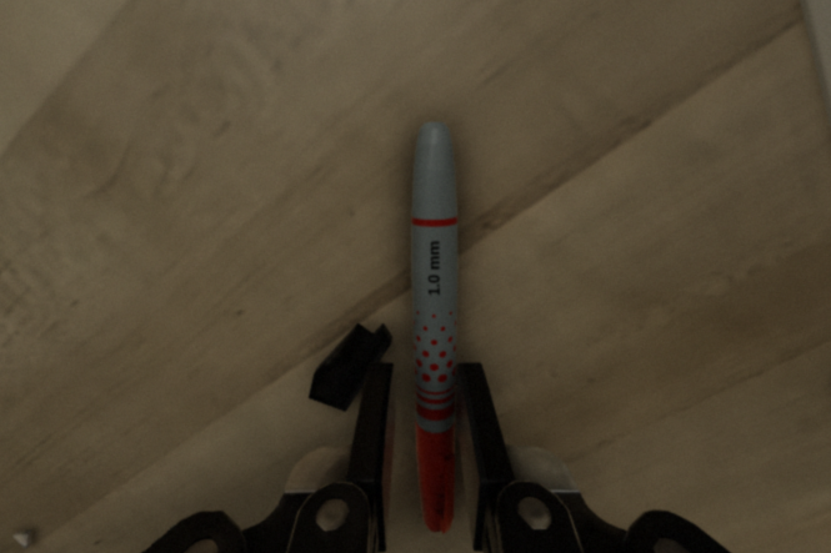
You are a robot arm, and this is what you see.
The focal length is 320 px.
With the gripper as reference, the point at (180,443) sits to the left.
In this image, the point at (170,311) sits on the gripper's left.
The axial distance from the jaws to the point at (170,311) is 10mm.
Distance from the fingertips to the point at (654,215): 81mm.
